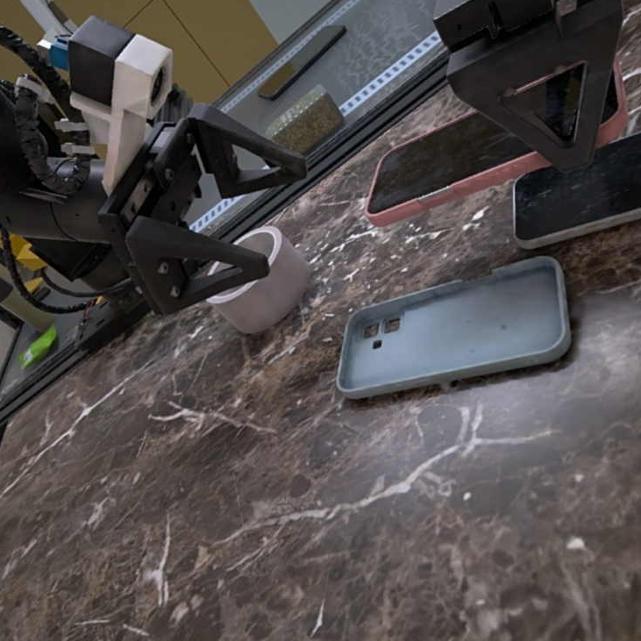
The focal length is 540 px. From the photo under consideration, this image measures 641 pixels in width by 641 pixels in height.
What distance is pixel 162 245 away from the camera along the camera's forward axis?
12.37 inches

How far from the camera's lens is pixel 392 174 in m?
0.36

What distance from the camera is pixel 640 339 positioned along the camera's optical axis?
278mm

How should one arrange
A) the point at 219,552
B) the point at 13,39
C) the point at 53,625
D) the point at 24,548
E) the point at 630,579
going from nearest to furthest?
the point at 630,579, the point at 13,39, the point at 219,552, the point at 53,625, the point at 24,548

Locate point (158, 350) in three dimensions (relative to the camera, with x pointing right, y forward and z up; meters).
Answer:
(-0.174, 0.584, -0.033)

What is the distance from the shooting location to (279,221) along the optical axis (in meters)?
0.61

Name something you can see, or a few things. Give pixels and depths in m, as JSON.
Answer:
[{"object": "light blue phone case", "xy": [503, 329], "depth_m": 0.330}, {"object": "pink phone case", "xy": [394, 216], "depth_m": 0.337}]

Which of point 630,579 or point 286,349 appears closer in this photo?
point 630,579

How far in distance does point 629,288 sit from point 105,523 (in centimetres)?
42.1

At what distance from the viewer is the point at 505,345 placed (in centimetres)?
32.2

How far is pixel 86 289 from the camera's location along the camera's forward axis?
0.84 meters

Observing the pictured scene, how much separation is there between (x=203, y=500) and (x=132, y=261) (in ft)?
0.59

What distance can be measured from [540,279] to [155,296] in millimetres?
240

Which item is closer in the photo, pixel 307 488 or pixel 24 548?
pixel 307 488

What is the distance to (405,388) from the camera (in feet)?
1.12

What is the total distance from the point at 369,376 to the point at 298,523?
0.11 m

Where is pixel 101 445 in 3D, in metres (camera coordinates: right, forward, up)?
(-0.215, 0.529, -0.124)

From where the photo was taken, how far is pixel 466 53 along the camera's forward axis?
0.24 m
